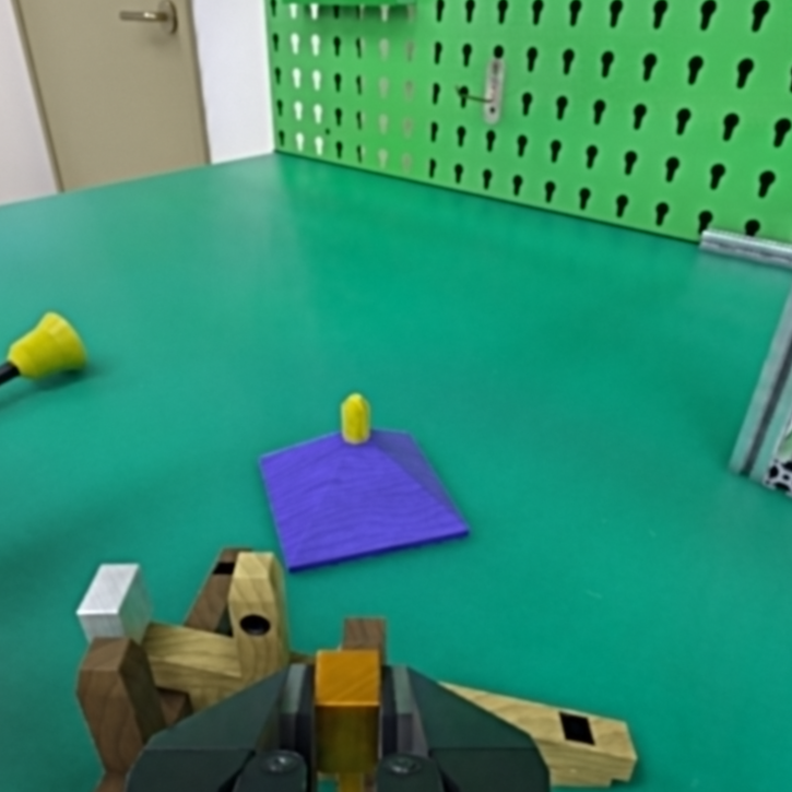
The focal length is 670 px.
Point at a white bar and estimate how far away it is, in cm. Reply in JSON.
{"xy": [110, 606], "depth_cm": 19.6}
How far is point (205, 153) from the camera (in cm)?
171.5
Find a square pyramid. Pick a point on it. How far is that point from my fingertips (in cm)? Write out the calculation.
Where the fingertips would meet: pixel (349, 736), depth ≈ 13.0 cm
Square pyramid: pixel (409, 506), depth ≈ 34.7 cm
Ahead = object depth − fingertip depth = 34.7 − 13.0 = 21.7 cm
Right of the fingertips ≈ 2.4 cm
Down from the fingertips ≈ -1.6 cm
Straight-line distance = √(ahead² + right² + down²) = √(21.7² + 2.4² + (-1.6)²) = 21.9 cm
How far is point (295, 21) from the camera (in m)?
1.07
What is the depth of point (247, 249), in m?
0.76
